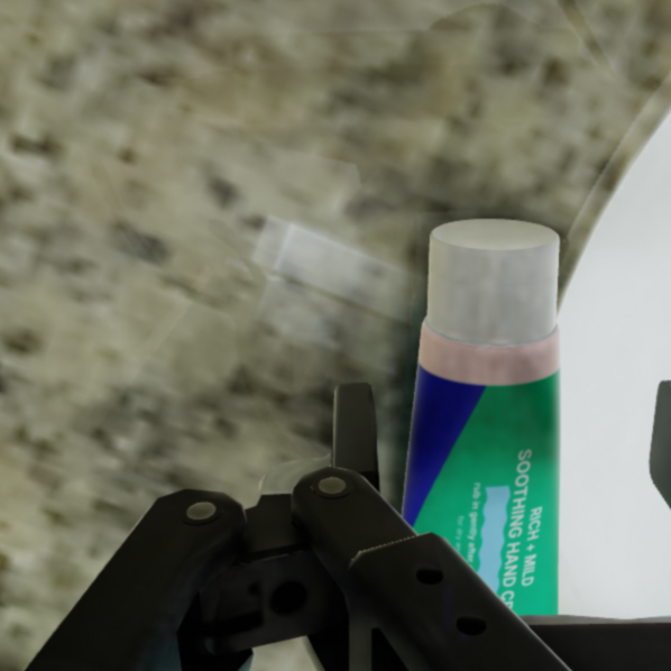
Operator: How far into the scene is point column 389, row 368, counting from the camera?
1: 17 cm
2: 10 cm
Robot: 1
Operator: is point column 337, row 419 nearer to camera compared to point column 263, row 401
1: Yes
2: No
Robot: 1
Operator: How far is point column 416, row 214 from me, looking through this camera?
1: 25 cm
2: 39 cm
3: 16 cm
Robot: 3
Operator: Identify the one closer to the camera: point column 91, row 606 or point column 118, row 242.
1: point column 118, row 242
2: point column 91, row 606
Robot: 2
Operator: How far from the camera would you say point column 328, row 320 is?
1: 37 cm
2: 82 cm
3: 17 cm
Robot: 3
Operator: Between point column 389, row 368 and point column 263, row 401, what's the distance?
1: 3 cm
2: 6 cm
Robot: 1
